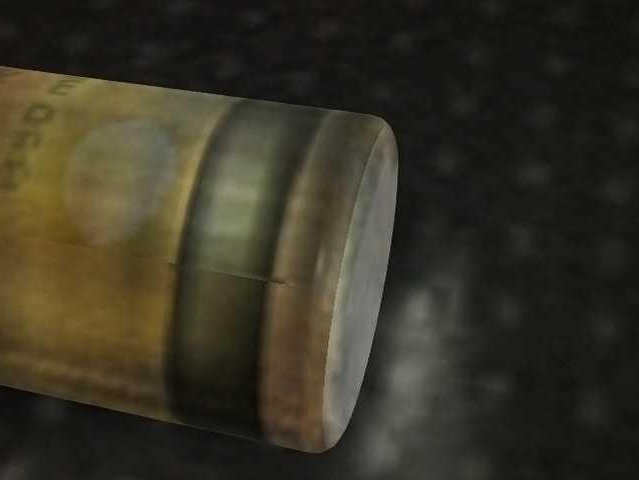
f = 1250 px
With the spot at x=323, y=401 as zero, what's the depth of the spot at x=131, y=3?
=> Looks like 17.5 cm.
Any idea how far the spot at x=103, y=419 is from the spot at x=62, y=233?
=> I get 6.3 cm.
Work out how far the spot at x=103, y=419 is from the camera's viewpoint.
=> 29.6 cm from the camera.
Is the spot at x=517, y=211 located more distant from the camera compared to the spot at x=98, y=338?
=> yes
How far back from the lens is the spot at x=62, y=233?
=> It's about 25.0 cm away.
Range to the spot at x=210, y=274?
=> That's 24.4 cm.
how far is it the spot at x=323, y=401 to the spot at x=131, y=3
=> About 21.8 cm apart.
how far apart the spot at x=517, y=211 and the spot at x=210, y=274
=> My estimate is 13.1 cm.
